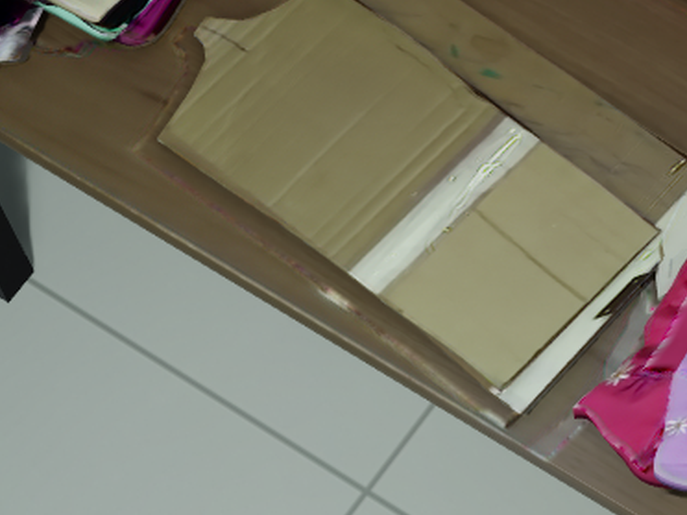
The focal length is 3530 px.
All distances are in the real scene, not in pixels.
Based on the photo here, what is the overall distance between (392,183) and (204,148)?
161 mm

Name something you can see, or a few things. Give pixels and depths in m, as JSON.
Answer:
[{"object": "hot-pink garment", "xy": [645, 373], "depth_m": 2.687}, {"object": "tan cardboard sheet", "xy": [329, 150], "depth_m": 2.864}]

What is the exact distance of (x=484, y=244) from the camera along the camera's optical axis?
2801 mm

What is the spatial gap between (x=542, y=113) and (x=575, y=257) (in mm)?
137

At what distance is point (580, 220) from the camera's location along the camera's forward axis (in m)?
2.801

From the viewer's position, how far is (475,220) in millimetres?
2812

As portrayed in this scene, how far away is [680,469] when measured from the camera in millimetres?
2620

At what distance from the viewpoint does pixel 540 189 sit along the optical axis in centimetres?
281.8

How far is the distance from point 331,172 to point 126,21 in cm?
22.4

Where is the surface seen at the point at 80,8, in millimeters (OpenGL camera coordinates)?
(-217, 206, -2920)

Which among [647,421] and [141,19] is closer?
[647,421]

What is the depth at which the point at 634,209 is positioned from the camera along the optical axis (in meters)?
2.803

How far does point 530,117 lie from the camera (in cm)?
285.5

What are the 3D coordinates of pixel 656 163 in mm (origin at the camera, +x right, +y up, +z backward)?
(251, 75, -2821)

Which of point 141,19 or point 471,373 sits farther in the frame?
point 141,19

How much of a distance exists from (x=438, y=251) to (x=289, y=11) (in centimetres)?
26.6

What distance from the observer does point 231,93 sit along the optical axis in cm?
290.3
